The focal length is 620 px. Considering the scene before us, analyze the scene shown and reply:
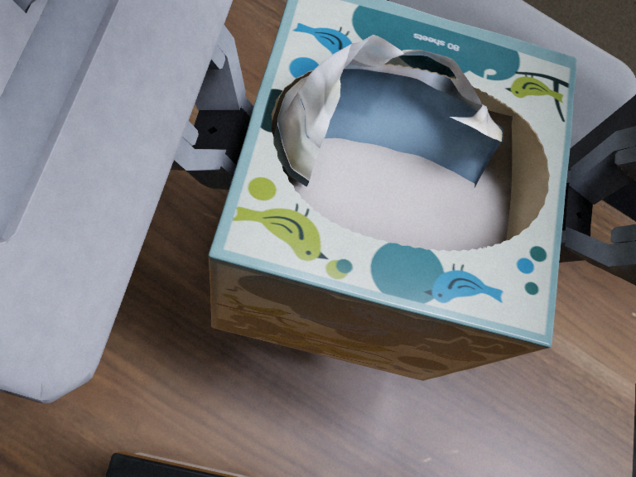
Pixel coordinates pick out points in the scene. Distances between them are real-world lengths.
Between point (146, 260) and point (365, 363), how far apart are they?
0.159 metres

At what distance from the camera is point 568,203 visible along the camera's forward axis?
22.4cm

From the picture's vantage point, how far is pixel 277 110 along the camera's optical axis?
24.0cm

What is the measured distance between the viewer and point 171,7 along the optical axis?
167mm

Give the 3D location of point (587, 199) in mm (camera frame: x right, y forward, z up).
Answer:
(101, 232, 15)

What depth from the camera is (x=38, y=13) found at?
13.1cm

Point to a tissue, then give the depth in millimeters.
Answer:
(448,121), 234 millimeters

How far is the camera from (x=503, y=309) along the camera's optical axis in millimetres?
195

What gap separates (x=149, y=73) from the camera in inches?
6.37

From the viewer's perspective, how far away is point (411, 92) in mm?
232

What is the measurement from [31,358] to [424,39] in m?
0.164

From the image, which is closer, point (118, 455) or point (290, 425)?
point (118, 455)

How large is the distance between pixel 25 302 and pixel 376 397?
27.7 cm

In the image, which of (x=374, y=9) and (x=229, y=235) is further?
(x=374, y=9)

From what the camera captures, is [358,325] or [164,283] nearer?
[358,325]

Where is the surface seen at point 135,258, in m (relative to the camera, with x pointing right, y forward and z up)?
(-0.048, 0.164, -0.005)

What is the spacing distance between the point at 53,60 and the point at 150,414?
0.262 meters

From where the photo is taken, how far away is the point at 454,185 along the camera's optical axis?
0.240 m
